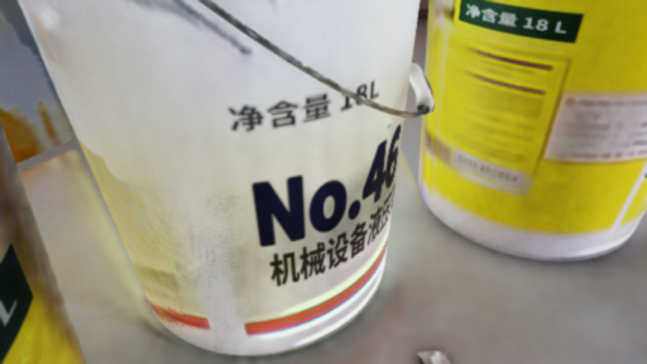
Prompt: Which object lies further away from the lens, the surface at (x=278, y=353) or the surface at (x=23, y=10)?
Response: The surface at (x=278, y=353).

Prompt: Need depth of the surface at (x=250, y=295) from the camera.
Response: ~34.8 cm.

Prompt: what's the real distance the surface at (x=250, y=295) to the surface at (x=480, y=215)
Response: ~27.1 cm.

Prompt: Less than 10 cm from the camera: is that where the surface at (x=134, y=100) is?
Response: No.

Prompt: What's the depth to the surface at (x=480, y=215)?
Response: ~49.2 cm.

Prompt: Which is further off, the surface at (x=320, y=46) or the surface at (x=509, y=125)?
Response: The surface at (x=509, y=125).

